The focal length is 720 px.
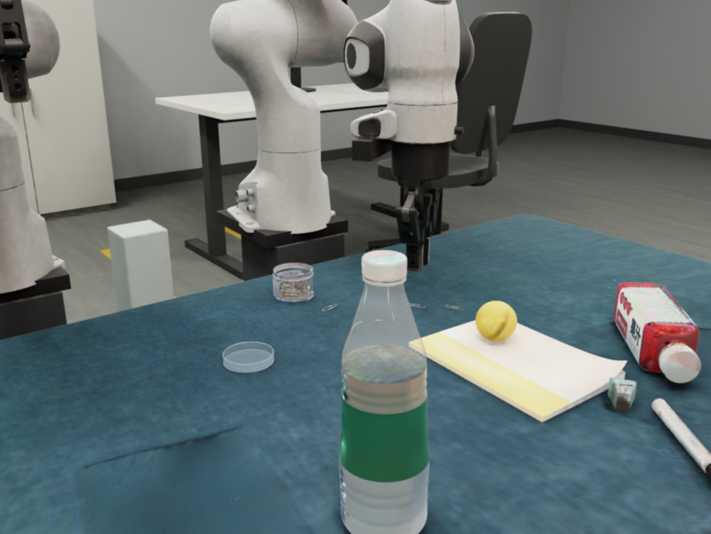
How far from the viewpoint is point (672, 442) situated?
0.68 meters

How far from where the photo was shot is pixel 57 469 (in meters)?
0.64

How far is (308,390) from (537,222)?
766mm

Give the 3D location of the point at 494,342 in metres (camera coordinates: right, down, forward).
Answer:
(0.167, 0.091, 0.869)

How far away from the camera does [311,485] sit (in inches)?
24.33

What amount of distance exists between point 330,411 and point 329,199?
2.182 feet

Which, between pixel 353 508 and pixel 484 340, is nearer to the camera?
pixel 353 508

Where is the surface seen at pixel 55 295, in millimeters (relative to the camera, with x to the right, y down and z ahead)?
(-437, 42, 1043)

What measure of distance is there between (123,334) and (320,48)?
0.58 meters

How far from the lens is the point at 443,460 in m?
0.65

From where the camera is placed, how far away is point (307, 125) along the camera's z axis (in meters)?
1.23

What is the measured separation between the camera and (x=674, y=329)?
2.577 feet

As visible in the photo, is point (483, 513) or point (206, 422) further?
point (206, 422)

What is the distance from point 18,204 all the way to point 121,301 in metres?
0.31

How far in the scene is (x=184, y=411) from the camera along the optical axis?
2.404 feet

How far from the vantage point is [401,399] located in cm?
50.2

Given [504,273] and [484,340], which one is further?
[504,273]
